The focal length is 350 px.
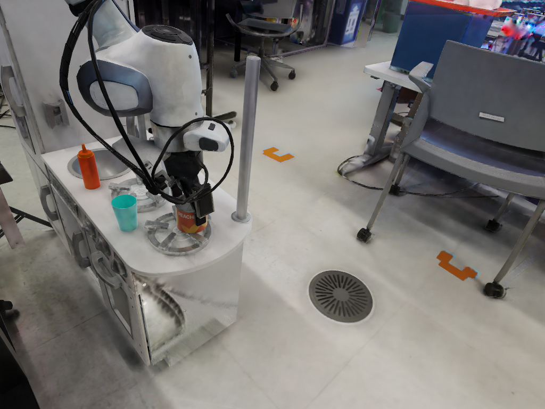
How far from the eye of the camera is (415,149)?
1.271 meters

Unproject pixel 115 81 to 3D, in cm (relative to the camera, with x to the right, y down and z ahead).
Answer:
(-22.0, -17.2, 49.1)

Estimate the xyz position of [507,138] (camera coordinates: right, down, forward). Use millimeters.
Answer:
(741, -207, 1104)

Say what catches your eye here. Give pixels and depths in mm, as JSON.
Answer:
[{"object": "orange-red squeeze bottle", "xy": [92, 181], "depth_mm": 824}, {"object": "toy cabinet door", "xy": [50, 204], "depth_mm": 1104}, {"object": "red tray", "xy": [494, 12], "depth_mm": 1256}, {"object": "toy oven door", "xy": [109, 284], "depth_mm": 766}, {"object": "teal cup", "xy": [128, 214], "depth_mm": 707}]

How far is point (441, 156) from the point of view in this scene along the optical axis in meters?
1.220

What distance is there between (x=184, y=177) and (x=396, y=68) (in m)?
1.324

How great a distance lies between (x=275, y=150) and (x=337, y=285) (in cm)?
101.4

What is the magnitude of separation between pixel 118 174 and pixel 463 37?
1.348m

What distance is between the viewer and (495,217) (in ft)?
5.403

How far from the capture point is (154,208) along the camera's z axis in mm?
801

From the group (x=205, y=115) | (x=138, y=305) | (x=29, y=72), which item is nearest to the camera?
(x=205, y=115)

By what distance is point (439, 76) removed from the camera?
1.144 m

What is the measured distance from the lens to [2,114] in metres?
2.015

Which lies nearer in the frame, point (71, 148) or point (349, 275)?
point (71, 148)

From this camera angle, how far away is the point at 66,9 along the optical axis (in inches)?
31.85

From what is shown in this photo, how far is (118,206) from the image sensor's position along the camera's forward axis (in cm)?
73.0

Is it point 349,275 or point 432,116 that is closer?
point 432,116

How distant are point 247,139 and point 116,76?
0.879ft
